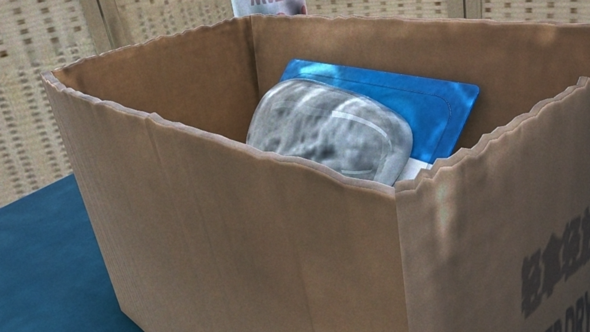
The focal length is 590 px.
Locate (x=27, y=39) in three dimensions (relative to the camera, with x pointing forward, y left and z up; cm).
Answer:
(100.3, 45.6, 21.6)

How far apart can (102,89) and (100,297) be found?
0.429ft

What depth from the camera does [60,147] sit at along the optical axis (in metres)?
1.08

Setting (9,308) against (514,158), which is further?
(9,308)

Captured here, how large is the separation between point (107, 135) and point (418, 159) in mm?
130

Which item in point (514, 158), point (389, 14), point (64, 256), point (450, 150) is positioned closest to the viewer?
point (514, 158)

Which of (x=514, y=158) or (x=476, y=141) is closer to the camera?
(x=514, y=158)

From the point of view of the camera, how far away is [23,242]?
44.9 cm

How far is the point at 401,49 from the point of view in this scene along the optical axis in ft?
0.93

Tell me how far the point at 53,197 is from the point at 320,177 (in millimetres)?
445

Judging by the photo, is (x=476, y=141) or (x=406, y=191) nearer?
(x=406, y=191)

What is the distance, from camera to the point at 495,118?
0.836 ft

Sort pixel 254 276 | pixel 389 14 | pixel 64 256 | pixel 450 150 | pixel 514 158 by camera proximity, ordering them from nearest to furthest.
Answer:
pixel 514 158 < pixel 254 276 < pixel 450 150 < pixel 64 256 < pixel 389 14

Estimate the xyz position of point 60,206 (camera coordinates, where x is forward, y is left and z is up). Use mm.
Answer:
(500, 199, -35)

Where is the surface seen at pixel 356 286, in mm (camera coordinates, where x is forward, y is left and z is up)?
(142, -15, -29)

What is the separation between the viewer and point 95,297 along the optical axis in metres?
0.36

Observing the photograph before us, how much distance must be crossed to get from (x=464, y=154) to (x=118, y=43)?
3.432ft

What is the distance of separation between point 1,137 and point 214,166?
3.175 feet

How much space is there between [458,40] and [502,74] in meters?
0.03

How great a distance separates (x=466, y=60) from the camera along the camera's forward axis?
10.13 inches

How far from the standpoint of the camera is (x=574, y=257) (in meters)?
0.18

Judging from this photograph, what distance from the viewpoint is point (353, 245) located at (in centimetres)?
13.7

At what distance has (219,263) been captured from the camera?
0.653 ft
